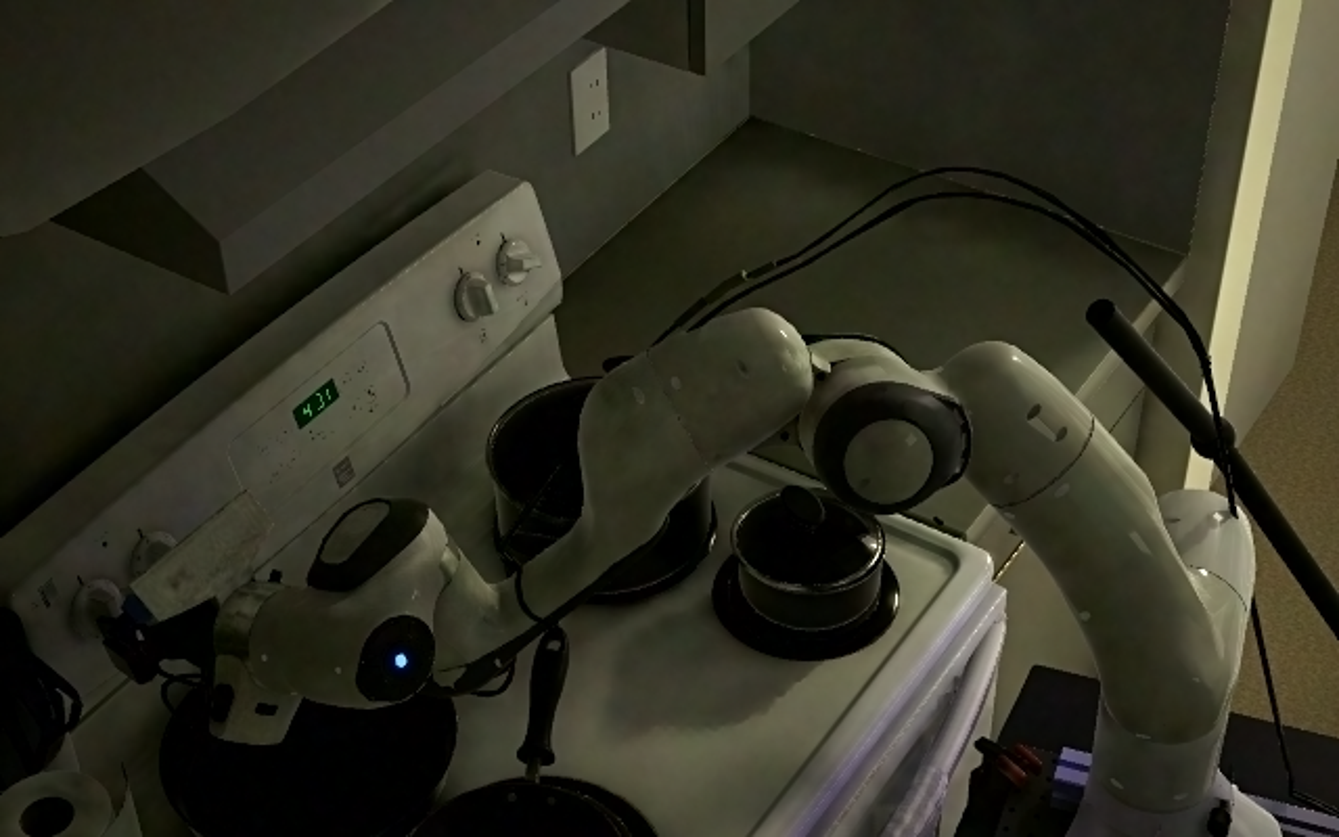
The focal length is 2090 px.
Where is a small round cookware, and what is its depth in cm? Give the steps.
Pixel: (814, 547)
Opposite edges: (730, 532), (880, 546)
Span in pixels = √((880 - 730)² + (546 - 532)²) = 151 px
Real span ≈ 14.9 cm
Depth = focal length × real span / span in pixels = 2090 × 14.9 / 151 = 206.2 cm
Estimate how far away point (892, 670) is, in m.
2.032
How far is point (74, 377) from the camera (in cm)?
186.1
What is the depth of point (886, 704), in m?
2.000
